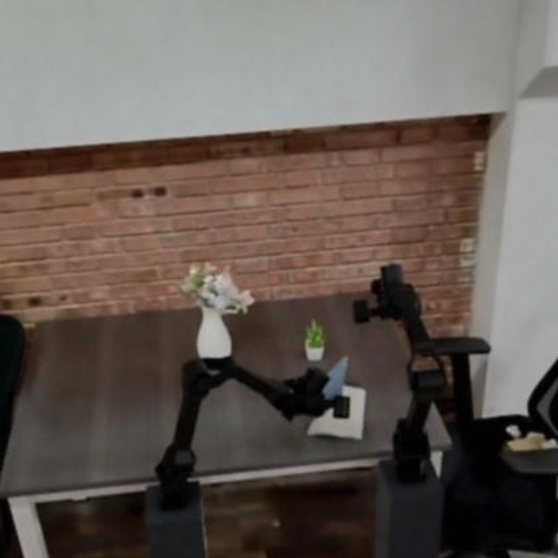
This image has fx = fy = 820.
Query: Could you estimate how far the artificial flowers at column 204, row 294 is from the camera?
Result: 2.44 m.
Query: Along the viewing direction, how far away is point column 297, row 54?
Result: 2.39 m.
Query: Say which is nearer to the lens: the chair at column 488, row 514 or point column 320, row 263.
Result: The chair at column 488, row 514.
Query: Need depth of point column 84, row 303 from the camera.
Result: 2.85 m.
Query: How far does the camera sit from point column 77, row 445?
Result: 2.29 m.
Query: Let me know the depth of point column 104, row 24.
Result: 2.27 m.
